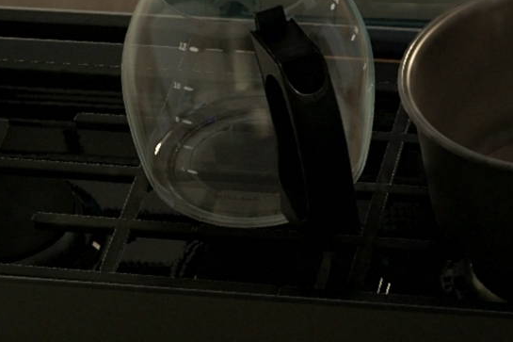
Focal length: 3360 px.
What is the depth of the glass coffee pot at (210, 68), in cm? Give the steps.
True span ~ 15.1 cm
Edges: (121, 64), (374, 95)
Apparent span = sqrt((374 - 121)**2 + (95 - 64)**2) = 255 px
Distance from the camera = focal length * true span / apparent span = 3360 * 15.1 / 255 = 199.0 cm
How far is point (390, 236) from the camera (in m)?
2.093
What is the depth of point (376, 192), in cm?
202.8
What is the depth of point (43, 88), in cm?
222.3
